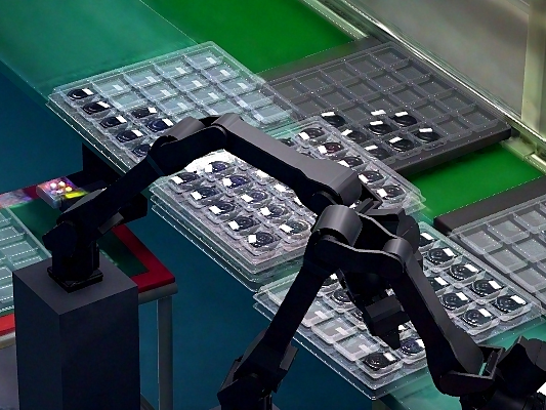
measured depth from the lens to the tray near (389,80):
14.5 ft
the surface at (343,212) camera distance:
11.1 ft
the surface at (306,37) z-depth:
15.1 ft
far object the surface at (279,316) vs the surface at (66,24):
The surface at (66,24)
